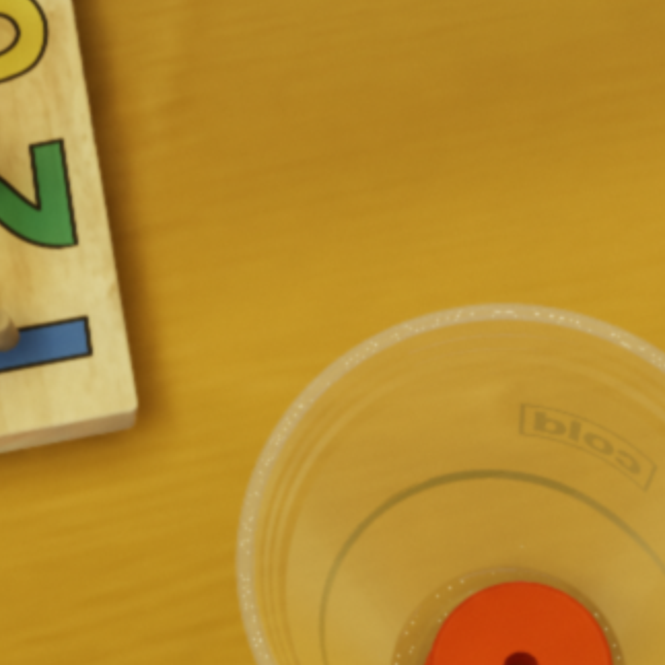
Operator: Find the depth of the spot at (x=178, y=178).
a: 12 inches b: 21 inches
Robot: b
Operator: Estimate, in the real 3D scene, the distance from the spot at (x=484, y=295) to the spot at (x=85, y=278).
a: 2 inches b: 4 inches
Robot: b
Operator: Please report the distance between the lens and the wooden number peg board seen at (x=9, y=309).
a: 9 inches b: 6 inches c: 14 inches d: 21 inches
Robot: d
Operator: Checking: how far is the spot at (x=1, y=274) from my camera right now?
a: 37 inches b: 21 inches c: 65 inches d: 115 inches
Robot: b
